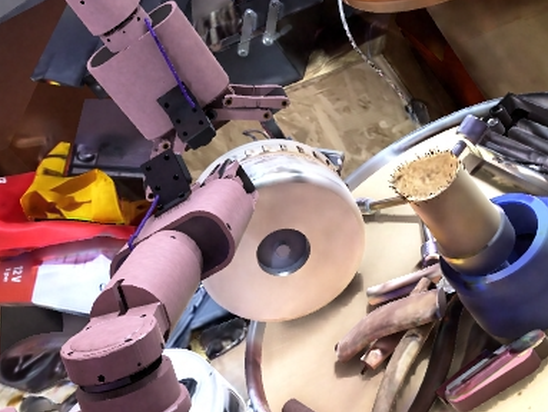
Operator: From where the camera is, is the red utility knife at (x=498, y=378) the more distant one compared to the red bag at (x=0, y=221)? Answer yes or no.
Robot: No
Operator: Is the round bristle brush at (x=435, y=193) further back in the scene than the surface at (x=82, y=25)? Answer yes or no.
Robot: No
Operator: Is the yellow bag at (x=40, y=196) or the surface at (x=43, y=115) the nearer one?
Robot: The yellow bag at (x=40, y=196) is in front.
Operator: Given the surface at (x=411, y=97) and the surface at (x=349, y=308), return the one closer to the camera.
Robot: That's the surface at (x=349, y=308).
Operator: How far does the camera sit from the surface at (x=66, y=241)?
Robot: Estimated at 7.0 ft.
Operator: For my depth test, please say which of the surface at (x=183, y=229) and the surface at (x=183, y=369) is the farther object.
Robot: The surface at (x=183, y=369) is further.
Operator: Distance from the red bag at (x=0, y=221) to the round bristle brush at (x=435, y=193)?
Robot: Just about 4.8 ft.
